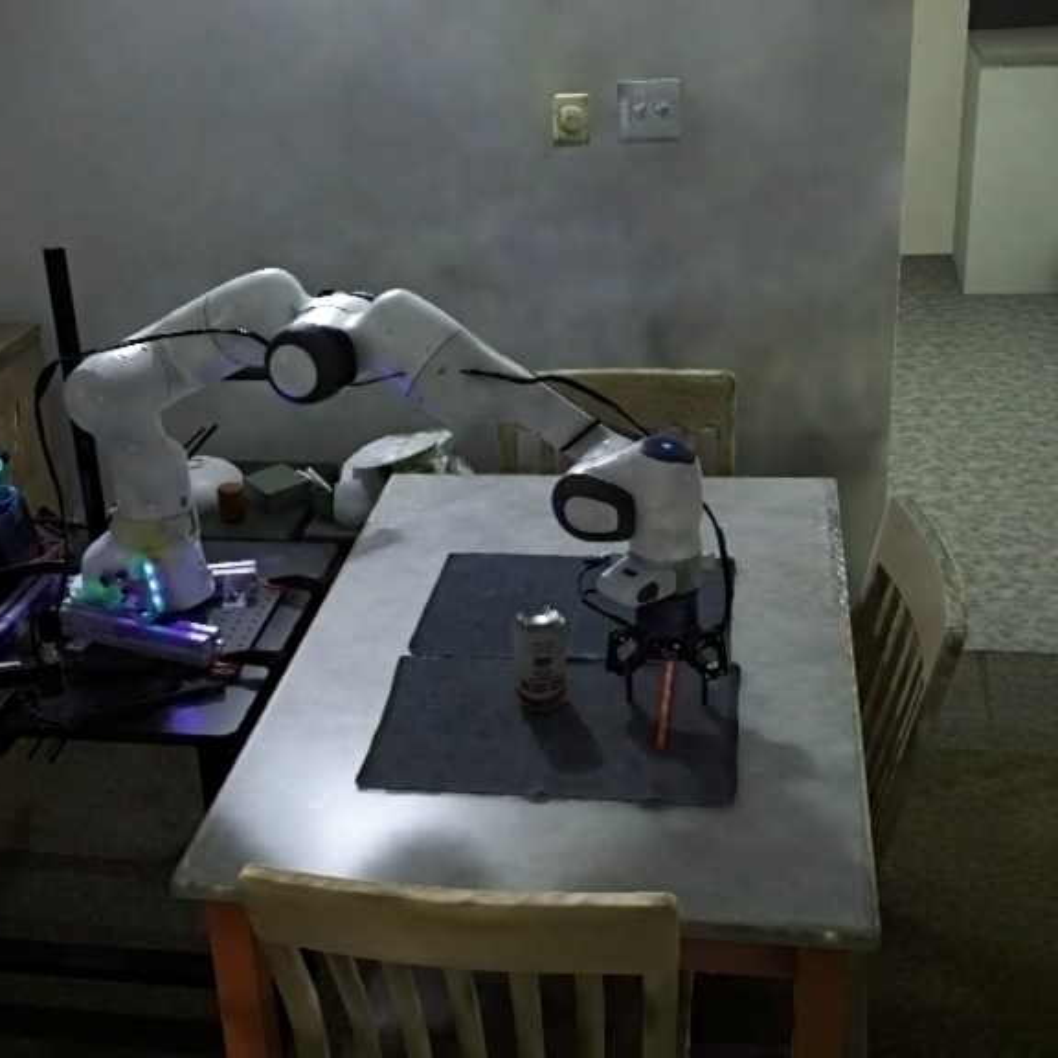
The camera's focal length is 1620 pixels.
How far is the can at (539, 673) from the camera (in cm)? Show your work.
Physical size ≈ 13.4 cm
Edge pixels: (539, 606), (539, 710)
Size in the image = 710 − 606 = 104 px
Distance from the camera = focal length × physical size / size in the image = 1620 × 13.4 / 104 = 208.7 cm
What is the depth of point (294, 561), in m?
2.60
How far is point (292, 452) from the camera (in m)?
3.83
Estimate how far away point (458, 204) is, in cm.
348.3
